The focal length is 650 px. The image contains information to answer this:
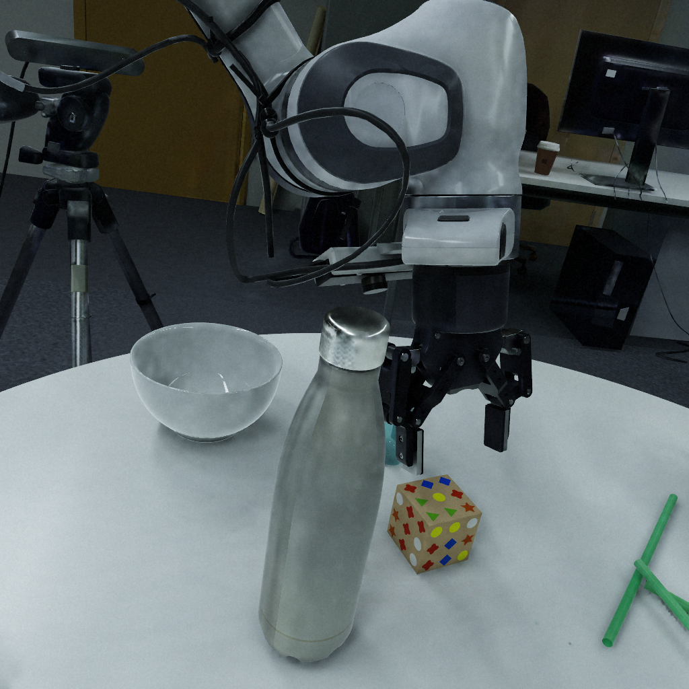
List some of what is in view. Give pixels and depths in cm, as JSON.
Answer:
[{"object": "grey metal bottle", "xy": [323, 469], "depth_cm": 37.4}, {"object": "bowl", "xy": [244, 369], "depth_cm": 72.6}, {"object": "patterned cube", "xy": [426, 519], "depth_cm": 52.3}, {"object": "long green straw", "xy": [621, 612], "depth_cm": 52.5}]

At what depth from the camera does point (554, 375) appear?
92.5 centimetres

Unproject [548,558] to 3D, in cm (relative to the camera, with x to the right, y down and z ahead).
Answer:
(18.3, 19.3, 58.1)

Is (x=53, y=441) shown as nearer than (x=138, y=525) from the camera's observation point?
No

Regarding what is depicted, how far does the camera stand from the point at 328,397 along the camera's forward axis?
36.8 cm

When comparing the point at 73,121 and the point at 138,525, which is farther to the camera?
the point at 73,121

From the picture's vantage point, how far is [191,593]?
48.9 cm

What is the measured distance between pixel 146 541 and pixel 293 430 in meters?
0.223

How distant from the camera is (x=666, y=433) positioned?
0.821 m

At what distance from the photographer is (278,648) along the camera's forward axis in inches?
17.39

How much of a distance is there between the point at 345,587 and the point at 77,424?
1.214ft

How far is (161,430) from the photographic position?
66.8cm

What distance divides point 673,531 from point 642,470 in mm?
101

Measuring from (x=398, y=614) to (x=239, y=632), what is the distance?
4.81 inches

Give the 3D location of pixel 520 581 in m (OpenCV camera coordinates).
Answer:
(0.150, 0.202, 0.551)

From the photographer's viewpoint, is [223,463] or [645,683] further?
[223,463]

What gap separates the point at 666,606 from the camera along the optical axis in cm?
55.0

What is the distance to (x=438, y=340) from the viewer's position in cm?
49.1
